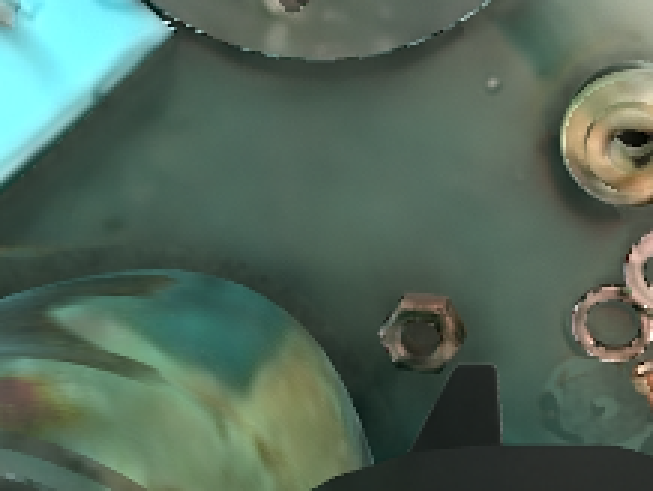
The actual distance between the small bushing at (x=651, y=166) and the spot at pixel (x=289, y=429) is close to 2.5 in.
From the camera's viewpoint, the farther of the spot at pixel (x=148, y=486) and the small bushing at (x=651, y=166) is the small bushing at (x=651, y=166).
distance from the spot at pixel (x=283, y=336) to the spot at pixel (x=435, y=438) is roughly 4.4 in
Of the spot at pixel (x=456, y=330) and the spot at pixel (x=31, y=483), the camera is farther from the spot at pixel (x=456, y=330).
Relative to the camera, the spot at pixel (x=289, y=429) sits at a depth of 9.1 in.
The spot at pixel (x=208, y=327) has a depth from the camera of 9.5 in.
